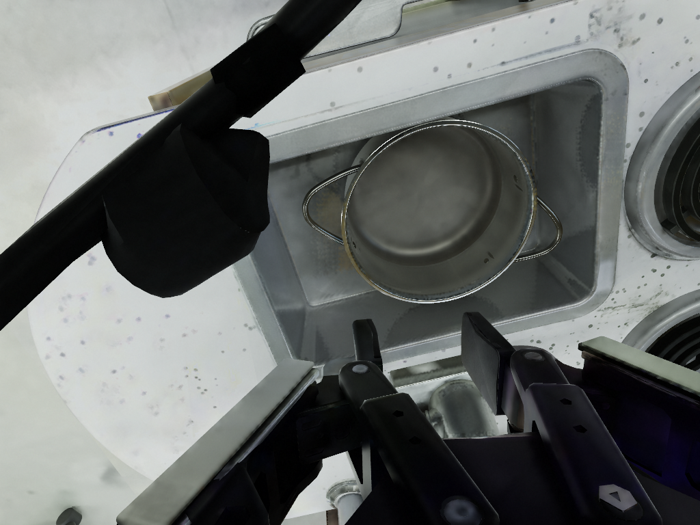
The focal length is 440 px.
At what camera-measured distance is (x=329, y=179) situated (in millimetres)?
273

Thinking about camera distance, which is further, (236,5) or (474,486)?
(236,5)

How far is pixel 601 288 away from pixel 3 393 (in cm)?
129.5

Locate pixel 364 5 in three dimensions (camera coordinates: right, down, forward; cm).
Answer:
(1.1, -19.5, 33.0)

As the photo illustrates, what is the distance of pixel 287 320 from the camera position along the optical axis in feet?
1.068

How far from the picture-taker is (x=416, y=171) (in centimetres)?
33.0

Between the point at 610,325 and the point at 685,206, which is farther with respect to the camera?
the point at 610,325

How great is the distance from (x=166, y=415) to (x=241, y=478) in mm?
304

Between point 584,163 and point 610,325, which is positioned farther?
point 610,325

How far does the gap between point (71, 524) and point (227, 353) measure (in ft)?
4.378

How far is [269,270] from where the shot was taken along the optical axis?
0.308 meters

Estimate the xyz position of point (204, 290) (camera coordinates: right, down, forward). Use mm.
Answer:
(-98, 19, 293)

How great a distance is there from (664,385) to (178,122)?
0.390 feet

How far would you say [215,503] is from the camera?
0.252ft

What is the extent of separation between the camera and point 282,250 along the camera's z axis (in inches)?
13.54

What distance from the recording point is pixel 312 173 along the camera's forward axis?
327 mm

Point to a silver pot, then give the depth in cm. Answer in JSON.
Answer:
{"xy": [443, 196], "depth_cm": 34.2}

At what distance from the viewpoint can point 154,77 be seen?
2.429 feet
